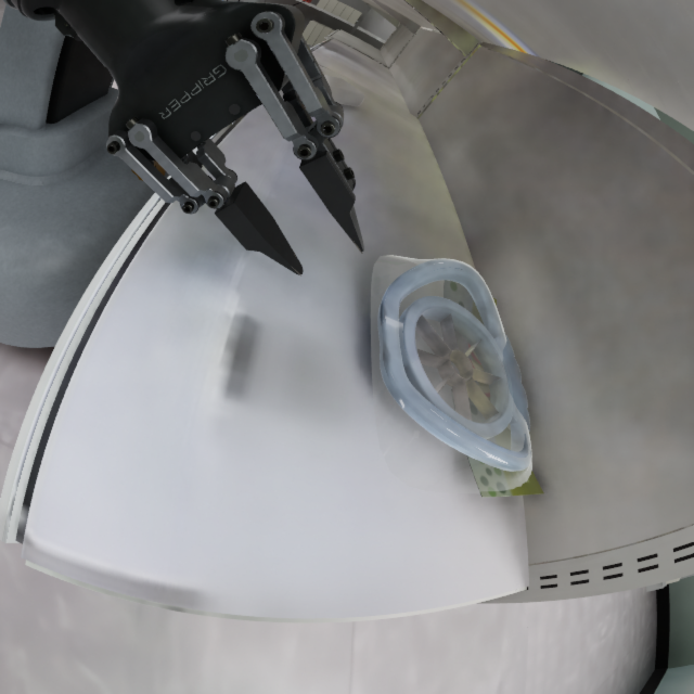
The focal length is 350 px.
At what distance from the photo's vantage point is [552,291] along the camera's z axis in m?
0.27

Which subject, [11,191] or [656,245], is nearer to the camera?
[656,245]

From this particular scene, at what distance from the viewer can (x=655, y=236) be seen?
18.2 centimetres

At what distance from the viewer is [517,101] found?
14.71 inches

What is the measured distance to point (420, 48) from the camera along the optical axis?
0.92 metres

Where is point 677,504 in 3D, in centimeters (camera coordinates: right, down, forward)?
(20.0, 9.5, 12.4)

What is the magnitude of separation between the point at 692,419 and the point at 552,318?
0.498ft

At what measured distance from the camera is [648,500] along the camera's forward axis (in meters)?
0.14

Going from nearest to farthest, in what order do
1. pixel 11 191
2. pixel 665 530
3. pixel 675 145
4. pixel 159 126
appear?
pixel 159 126 → pixel 665 530 → pixel 675 145 → pixel 11 191

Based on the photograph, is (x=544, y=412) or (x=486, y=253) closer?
(x=544, y=412)

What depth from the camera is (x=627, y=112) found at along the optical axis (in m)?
0.20

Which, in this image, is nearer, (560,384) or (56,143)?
(560,384)

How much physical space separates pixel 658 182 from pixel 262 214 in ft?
1.01

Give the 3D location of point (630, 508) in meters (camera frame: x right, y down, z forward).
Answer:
(0.184, 0.104, 0.153)

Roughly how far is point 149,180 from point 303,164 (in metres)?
0.07

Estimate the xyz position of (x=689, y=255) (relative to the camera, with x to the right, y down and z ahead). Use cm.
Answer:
(24.5, -6.6, 15.4)

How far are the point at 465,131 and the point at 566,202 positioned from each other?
30.7 centimetres

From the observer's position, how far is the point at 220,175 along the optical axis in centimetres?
14.1

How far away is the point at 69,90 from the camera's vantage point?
0.26 meters

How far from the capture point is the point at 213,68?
87 millimetres

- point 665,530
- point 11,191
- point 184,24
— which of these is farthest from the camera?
point 11,191

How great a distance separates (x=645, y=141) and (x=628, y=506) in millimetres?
307

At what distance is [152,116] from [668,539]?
1.106 ft
